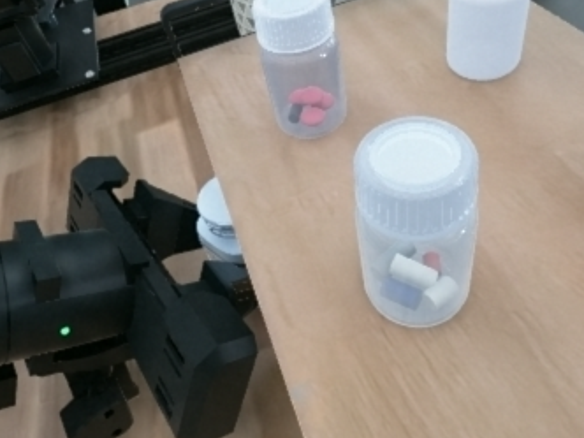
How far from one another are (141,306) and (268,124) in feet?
0.35

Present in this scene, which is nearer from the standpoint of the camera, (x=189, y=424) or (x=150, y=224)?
(x=189, y=424)

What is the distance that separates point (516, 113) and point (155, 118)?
381 mm

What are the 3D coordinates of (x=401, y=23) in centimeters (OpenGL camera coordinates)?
(6.2, 11.1, -27.8)

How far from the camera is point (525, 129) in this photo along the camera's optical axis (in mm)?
211

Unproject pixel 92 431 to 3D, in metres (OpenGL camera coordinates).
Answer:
(-0.101, -0.106, -0.270)

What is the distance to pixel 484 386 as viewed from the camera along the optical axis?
151mm

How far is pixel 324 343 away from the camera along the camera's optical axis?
168 millimetres

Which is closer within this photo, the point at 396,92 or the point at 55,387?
the point at 396,92

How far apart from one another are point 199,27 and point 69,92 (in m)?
0.17

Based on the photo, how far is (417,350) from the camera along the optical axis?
16.1 cm

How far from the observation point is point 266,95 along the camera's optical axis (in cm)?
25.7

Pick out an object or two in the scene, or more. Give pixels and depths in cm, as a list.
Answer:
- small white medicine bottle [479, 34]: 21.5 cm

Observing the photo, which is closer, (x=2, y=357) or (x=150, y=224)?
(x=2, y=357)

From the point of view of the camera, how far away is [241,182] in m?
0.22

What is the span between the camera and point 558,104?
8.52 inches

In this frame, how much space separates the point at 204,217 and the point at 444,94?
0.14 meters

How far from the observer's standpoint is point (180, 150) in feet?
1.55
